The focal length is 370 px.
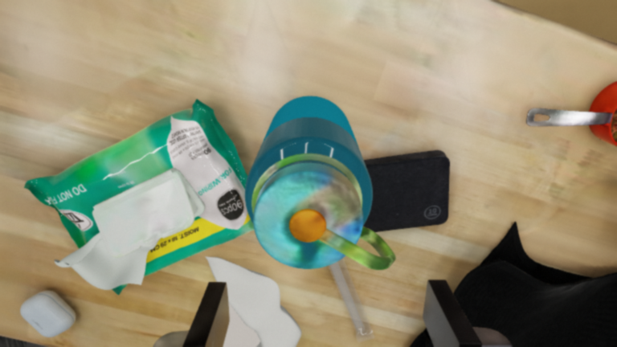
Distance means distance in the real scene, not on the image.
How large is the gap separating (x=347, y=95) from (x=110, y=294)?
40.8 centimetres

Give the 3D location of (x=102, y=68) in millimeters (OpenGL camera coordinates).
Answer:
(-220, 112, -400)

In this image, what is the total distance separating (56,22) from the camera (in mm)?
384

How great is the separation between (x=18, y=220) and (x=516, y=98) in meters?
0.608

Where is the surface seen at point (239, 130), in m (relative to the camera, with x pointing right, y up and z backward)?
(-0.079, 0.049, -0.424)

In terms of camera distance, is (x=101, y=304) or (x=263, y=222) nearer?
(x=263, y=222)

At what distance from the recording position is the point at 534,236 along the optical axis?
1.545 feet

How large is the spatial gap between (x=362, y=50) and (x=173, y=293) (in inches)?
15.45

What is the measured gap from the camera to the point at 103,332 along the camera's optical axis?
0.529 meters

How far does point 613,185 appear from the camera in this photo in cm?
44.6

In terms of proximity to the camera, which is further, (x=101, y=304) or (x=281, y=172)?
(x=101, y=304)

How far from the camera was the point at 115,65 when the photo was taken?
1.309 feet

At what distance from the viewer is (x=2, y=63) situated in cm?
39.9

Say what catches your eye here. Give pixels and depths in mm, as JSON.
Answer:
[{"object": "clear plastic tube", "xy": [343, 284], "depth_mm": 484}, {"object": "white earbud case", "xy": [37, 311], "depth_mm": 477}, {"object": "red cup", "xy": [603, 103], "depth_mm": 393}]

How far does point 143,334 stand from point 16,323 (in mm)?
176

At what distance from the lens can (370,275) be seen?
49.3cm

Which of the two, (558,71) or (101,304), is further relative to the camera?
(101,304)

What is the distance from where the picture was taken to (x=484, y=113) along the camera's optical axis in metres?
0.416
